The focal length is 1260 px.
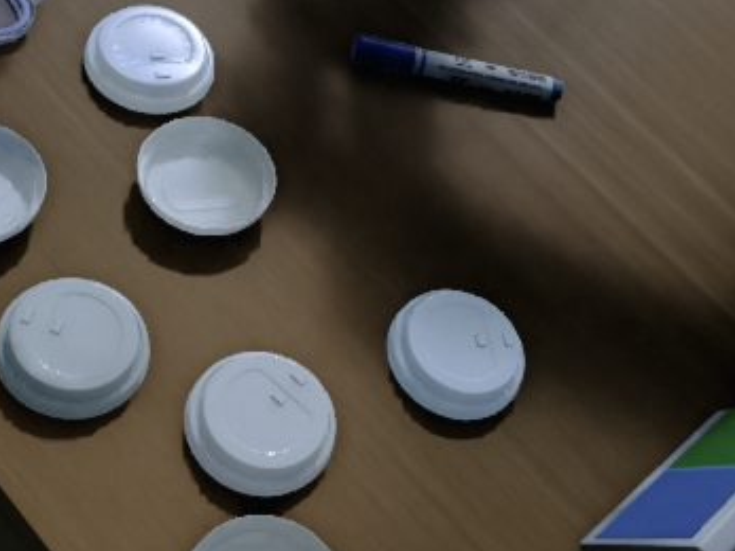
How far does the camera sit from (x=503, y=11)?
90.3cm

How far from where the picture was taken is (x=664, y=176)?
85.7 cm

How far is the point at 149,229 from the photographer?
2.376 ft

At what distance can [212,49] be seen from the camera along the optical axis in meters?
0.81

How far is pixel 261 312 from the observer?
2.345ft

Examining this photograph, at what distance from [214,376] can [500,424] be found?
16.7cm

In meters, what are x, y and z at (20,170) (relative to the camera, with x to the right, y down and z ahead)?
(-0.200, -0.060, 0.720)

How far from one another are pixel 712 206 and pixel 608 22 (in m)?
0.17

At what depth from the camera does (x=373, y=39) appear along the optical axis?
0.83 m

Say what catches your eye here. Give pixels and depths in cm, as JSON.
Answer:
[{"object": "white cup lid", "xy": [272, 399], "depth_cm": 66.7}]

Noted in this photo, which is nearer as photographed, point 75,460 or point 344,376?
point 75,460

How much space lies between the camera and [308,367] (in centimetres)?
70.4

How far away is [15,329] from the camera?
0.65m

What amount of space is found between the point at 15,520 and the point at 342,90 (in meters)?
0.35

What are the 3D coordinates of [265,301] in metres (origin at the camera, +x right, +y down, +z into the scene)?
(-0.058, 0.015, 0.719)

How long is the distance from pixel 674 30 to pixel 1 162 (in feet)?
1.66

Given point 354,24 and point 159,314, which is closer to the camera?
point 159,314

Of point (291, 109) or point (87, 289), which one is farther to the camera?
point (291, 109)
